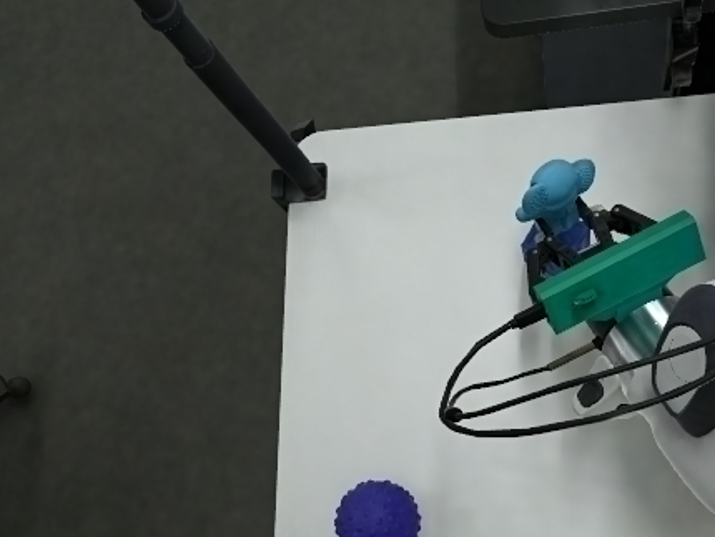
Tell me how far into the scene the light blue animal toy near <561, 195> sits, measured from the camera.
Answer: 72.3 cm
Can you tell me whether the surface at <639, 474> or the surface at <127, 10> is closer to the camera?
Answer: The surface at <639, 474>
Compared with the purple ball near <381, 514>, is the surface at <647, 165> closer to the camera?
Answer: No
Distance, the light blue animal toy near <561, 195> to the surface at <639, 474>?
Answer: 29.9 cm
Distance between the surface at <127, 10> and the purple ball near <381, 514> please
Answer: 174.4 cm
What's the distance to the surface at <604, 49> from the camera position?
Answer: 153.6 cm
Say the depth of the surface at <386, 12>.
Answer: 193.4 cm
